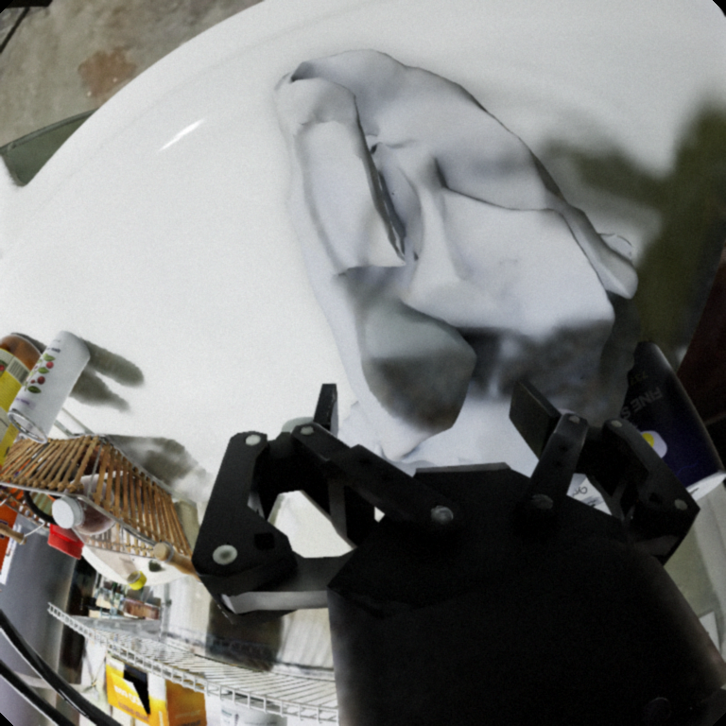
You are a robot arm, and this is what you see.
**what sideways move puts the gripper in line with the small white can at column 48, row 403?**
The left/right gap between the gripper fingers and the small white can at column 48, row 403 measures 10.7 in to the left.

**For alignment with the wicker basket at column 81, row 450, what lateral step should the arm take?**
The left/right gap between the gripper fingers and the wicker basket at column 81, row 450 measures 14.2 in to the left.

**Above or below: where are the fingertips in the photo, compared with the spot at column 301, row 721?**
The fingertips appear above the spot at column 301, row 721 in the photo.

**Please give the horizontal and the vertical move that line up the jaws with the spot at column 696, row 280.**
The sideways and vertical offset from the gripper's axis to the spot at column 696, row 280 is 9.3 in to the right and 2.8 in up.

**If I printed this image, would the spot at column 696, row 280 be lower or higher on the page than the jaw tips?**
In the image, the spot at column 696, row 280 appears higher than the jaw tips.

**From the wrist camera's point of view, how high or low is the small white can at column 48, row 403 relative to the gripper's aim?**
In the gripper frame, the small white can at column 48, row 403's up/down displacement from the approach line is 0.9 in down.

